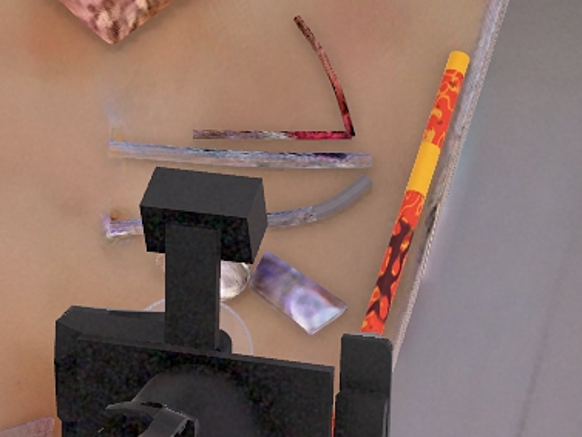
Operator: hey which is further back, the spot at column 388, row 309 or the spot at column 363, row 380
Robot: The spot at column 388, row 309.
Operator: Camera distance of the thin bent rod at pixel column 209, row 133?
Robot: Roughly 1.71 m.
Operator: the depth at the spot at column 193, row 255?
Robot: Roughly 1.01 m.
